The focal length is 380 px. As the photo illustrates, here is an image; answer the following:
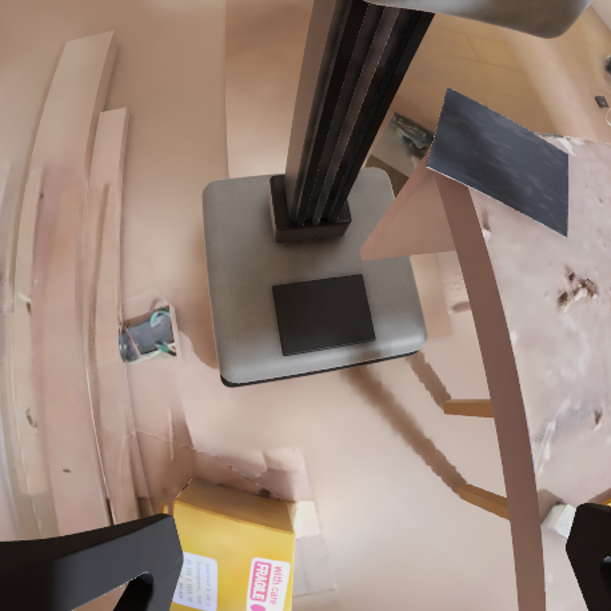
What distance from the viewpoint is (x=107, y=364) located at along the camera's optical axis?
881 mm

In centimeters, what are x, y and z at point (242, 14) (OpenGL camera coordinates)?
(-29.8, 117.1, -123.6)

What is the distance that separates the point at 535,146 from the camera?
263mm

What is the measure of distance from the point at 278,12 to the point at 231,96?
0.534 m

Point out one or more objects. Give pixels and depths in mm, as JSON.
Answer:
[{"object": "yellow parcel box", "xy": [250, 575], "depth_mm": 653}, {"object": "wooden board", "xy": [120, 424], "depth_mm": 853}, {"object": "dark grey scraper plate", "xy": [511, 170], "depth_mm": 253}]

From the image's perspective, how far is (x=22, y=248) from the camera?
0.874 metres

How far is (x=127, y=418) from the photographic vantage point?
86.2 cm

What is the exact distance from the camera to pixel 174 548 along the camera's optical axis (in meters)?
0.070

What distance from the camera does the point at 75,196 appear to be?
36.33 inches

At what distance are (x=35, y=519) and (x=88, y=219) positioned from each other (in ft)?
2.795

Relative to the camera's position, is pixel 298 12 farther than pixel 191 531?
Yes

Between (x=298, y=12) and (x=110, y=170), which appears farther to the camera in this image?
(x=298, y=12)

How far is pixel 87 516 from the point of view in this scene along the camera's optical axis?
75.5 centimetres

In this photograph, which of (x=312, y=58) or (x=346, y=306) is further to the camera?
(x=346, y=306)

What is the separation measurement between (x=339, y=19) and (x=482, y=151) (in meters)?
0.191

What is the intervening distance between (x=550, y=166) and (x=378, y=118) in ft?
0.798

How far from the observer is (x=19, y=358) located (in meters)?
0.816

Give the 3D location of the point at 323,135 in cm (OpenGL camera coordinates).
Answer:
(2.0, 21.9, -46.3)
